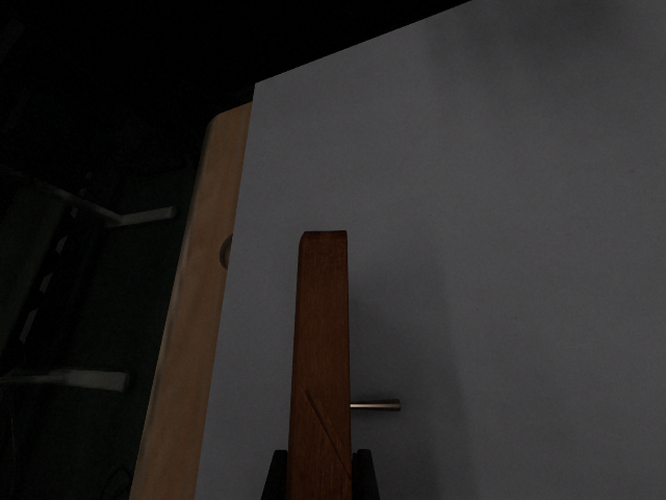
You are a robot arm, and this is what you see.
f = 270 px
Depth to pixel (291,198), please.
Approximately 0.287 metres
Which is at less depth: pixel (197,161) or pixel (575,120)?
Pixel (575,120)
Pixel (197,161) to pixel (575,120), how far?
Approximately 1.266 metres
From the camera, how far is pixel (8,314)?
Approximately 1.007 metres
